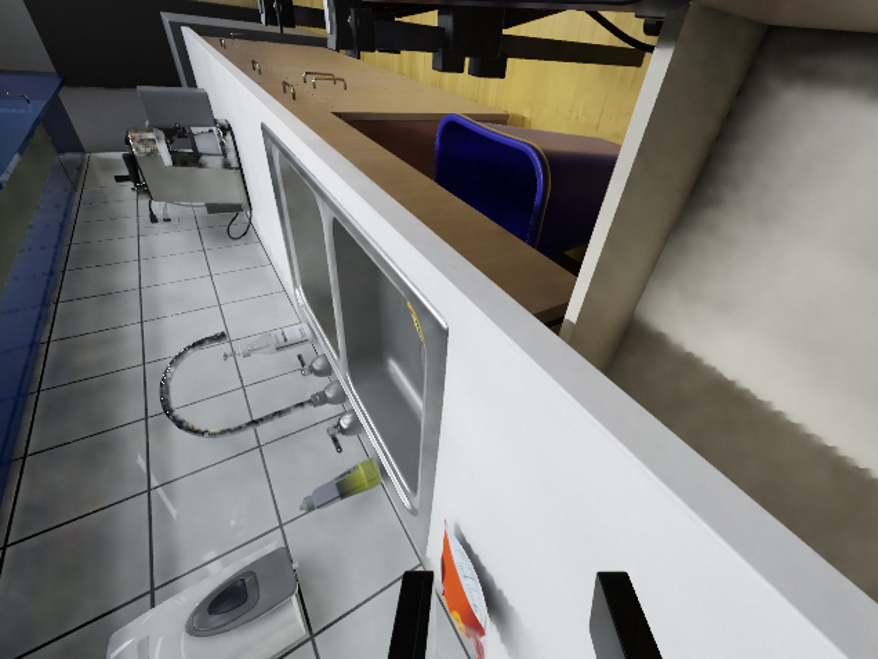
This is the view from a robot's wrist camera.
**Question:** The red snack bag near (474,608): how far in front of the fingers, along the direction the hand points, in inches? Number only.
**Answer:** 8.3

**Question:** Camera-to-pixel (769,558) range, in inches? Number only.
**Answer:** 7.0

**Question:** how much sideways and how much vertical for the gripper to target the red snack bag near (474,608)
[inches] Number only. Use signs: + is right and up.
**Answer:** -0.3, -12.9

**Question:** Relative to the hand, does pixel (769,558) fall on the left or right?
**Answer:** right

